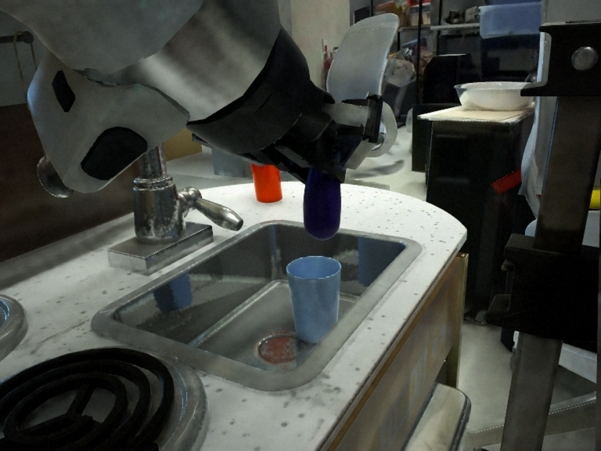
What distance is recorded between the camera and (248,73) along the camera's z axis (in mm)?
206

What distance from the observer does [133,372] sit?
10.45 inches

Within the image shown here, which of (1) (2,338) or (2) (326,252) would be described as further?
(2) (326,252)

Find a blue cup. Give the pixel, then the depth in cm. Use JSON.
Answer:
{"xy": [314, 275], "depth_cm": 45.5}

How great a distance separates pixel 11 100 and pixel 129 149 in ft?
0.977

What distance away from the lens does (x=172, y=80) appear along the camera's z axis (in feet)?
0.619

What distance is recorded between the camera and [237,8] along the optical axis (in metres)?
0.186

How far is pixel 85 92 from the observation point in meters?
0.203

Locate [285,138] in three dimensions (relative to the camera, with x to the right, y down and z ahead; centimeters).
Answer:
(-0.9, -5.2, 29.1)

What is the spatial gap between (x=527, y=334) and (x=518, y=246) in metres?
0.042

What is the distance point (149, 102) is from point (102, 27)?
0.122ft

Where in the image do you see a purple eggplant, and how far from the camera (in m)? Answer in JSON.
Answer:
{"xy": [328, 221], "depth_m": 0.371}

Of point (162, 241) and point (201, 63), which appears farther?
point (162, 241)

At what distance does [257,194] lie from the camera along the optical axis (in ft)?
2.007

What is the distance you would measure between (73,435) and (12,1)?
7.26 inches

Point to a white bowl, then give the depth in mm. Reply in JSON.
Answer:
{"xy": [487, 90], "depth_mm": 1201}

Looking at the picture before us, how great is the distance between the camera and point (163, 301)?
407 millimetres

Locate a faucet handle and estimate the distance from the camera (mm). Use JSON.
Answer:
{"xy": [231, 217], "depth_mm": 473}

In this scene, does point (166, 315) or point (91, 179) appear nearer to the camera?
point (91, 179)

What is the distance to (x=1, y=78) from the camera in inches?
16.82

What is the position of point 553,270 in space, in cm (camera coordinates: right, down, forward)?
(10.9, 1.9, 20.9)
